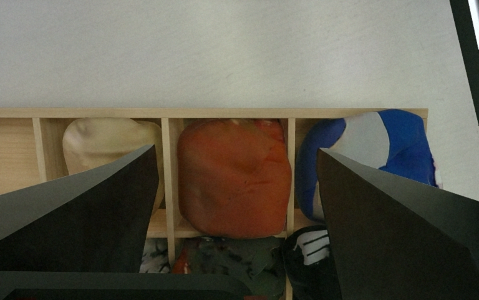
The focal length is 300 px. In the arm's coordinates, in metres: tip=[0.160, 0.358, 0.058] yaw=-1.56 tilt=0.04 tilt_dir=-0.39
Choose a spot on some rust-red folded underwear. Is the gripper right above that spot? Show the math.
Rust-red folded underwear: at (247, 166)
Where the gripper would land: (235, 157)
Offset right in the picture ≈ 0.008 m
Offset up in the picture ≈ -0.005 m
Picture right, in the arm's axes = (cos(yaw), sin(yaw)) = (cos(-1.56), sin(-1.56)) = (0.011, -1.000)
Picture up, in the arm's axes = (-sin(yaw), cos(yaw)) = (1.000, 0.011)
Move = offset right · picture right + offset up · picture up = 0.008 · (0.011, -1.000) + (-0.005) · (1.000, 0.011) = (-0.005, -0.008) m
New position = tip + move = (0.160, 0.358) + (-0.005, -0.008) = (0.155, 0.350) m
Distance to move = √((-0.005)² + (-0.008)²) = 0.009 m
Lined up (within 0.02 m)? 0.009 < 0.02, so yes
